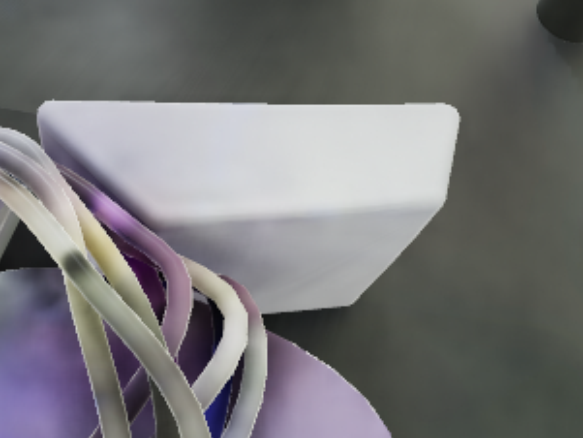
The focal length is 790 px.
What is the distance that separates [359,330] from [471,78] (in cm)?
12.5

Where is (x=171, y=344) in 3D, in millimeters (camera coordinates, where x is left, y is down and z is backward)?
(26, 27, -170)

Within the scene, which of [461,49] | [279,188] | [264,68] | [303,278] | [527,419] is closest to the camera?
[279,188]

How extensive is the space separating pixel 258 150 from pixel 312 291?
0.068m

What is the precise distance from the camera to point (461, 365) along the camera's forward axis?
276mm

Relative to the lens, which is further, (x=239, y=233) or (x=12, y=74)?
(x=12, y=74)

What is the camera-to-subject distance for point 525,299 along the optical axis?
292mm

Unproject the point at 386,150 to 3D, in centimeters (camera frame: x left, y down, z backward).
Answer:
(-2.4, -1.7, -20.0)

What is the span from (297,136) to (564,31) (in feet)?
0.656

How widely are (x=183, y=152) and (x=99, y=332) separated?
0.050 metres

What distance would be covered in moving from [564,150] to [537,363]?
92mm

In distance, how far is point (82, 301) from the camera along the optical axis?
0.161 metres

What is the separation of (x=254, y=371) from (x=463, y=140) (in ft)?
0.546

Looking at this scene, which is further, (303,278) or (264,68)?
(264,68)

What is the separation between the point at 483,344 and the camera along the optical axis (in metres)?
0.281

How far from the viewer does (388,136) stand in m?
0.202

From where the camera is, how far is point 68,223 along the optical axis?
165 millimetres

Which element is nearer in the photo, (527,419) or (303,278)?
(303,278)

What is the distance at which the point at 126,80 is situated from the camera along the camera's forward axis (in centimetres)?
30.0

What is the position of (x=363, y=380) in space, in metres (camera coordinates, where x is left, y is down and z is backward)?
(-0.023, 0.053, -0.267)

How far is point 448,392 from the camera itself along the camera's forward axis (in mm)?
271

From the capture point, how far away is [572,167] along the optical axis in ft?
1.059

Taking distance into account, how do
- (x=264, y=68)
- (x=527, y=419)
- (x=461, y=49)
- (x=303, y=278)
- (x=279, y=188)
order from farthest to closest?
(x=461, y=49) → (x=264, y=68) → (x=527, y=419) → (x=303, y=278) → (x=279, y=188)
